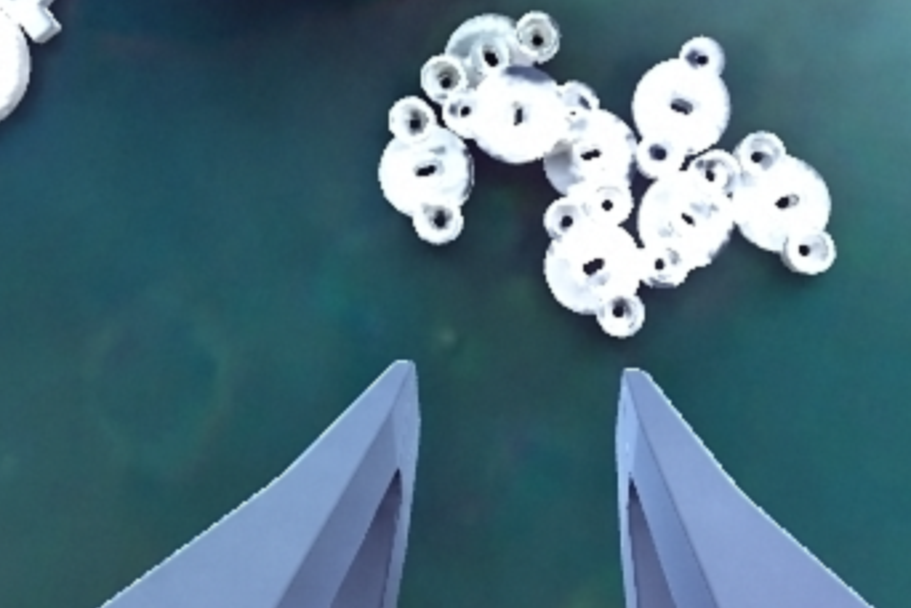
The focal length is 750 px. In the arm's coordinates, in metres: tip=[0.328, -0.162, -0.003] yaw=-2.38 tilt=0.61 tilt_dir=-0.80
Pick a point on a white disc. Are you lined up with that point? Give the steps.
White disc: at (414, 196)
Going straight down, the gripper lands at: (522, 365)
Gap right in the image ≈ -0.022 m
Gap up in the image ≈ 0.032 m
Image right, in the arm's axes = (cos(yaw), sin(yaw)) = (cos(-2.38), sin(-2.38)) = (-0.724, -0.690)
Image up, in the arm's axes = (-sin(yaw), cos(yaw)) = (0.690, -0.724)
Move = gap right × image right + gap up × image up = -0.022 × (-0.724, -0.690) + 0.032 × (0.690, -0.724) = (0.038, -0.008) m
New position = tip + move = (0.328, -0.162) + (0.038, -0.008) = (0.366, -0.170) m
Distance to move = √(0.038² + (-0.008)²) = 0.039 m
Lined up (within 0.02 m)? 0.039 ≥ 0.02, so no
